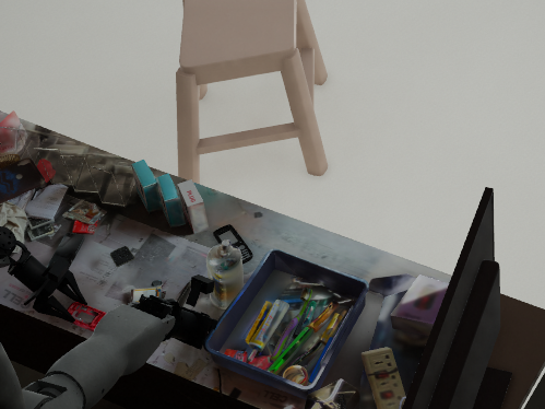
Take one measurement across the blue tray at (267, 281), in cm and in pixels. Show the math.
Real size ≈ 24.3 cm
Opposite edges: (238, 293), (340, 349)
Apparent size = √((340 - 238)² + (349 - 293)²) = 116 px
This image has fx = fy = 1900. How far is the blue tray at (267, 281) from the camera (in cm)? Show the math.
Depth = focal length · real size / apparent size = 1900 · 24.3 / 116 = 398.0 cm
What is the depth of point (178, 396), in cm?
456.8
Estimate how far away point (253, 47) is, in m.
4.942
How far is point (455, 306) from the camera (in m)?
3.505
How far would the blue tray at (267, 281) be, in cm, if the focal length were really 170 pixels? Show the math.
Depth = focal length · real size / apparent size = 170 · 24.3 / 116 = 35.6 cm
